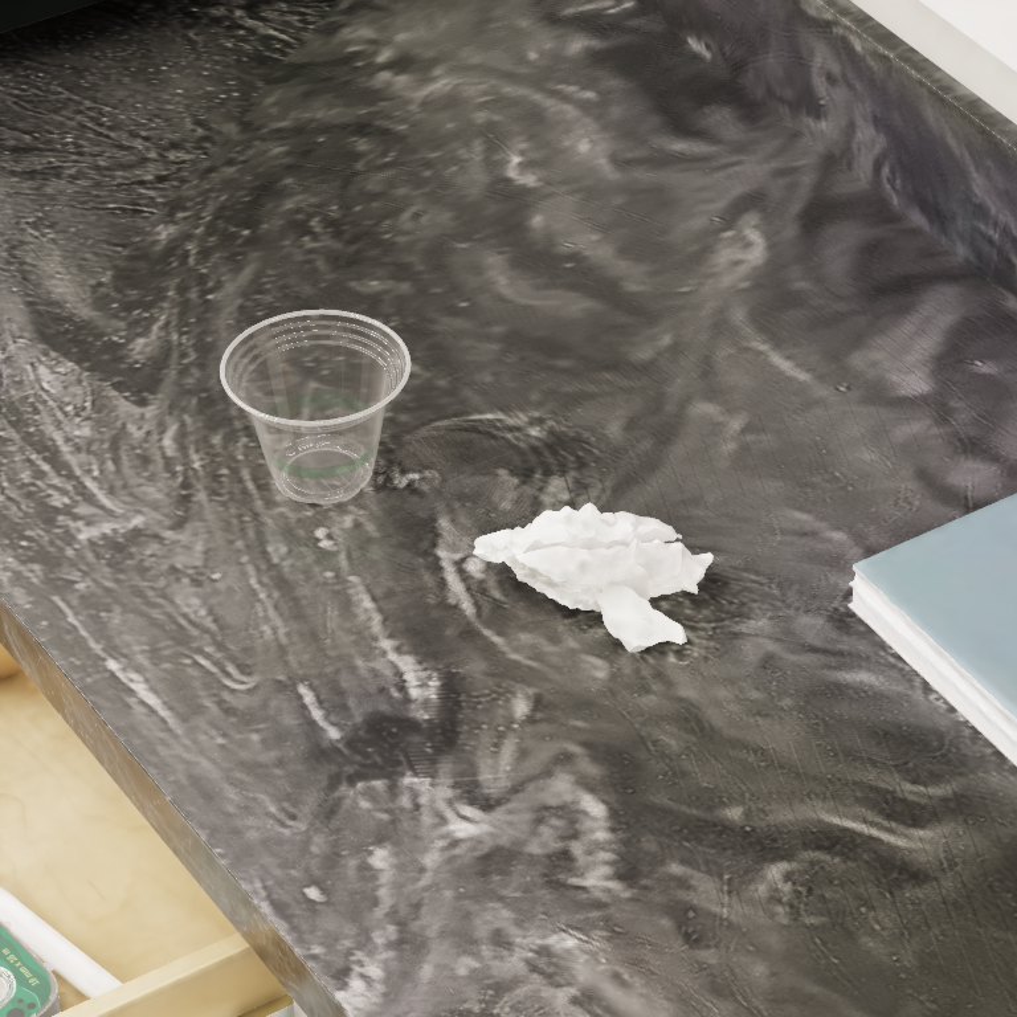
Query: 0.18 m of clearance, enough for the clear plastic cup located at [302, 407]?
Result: yes
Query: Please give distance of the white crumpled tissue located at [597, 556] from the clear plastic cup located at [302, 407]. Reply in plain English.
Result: Straight-line distance, the white crumpled tissue located at [597, 556] to the clear plastic cup located at [302, 407]: 0.22 m.
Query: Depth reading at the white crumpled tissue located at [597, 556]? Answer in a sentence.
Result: Looking through the camera, the white crumpled tissue located at [597, 556] is about 1.96 m away.
